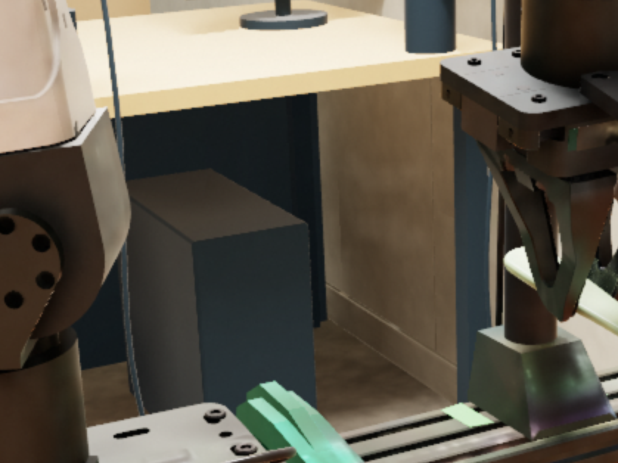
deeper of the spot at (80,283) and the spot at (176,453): the spot at (176,453)
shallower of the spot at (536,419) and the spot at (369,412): the spot at (536,419)
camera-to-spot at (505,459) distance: 0.602 m
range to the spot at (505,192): 0.533 m
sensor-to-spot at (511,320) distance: 0.635 m
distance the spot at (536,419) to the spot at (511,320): 0.048 m
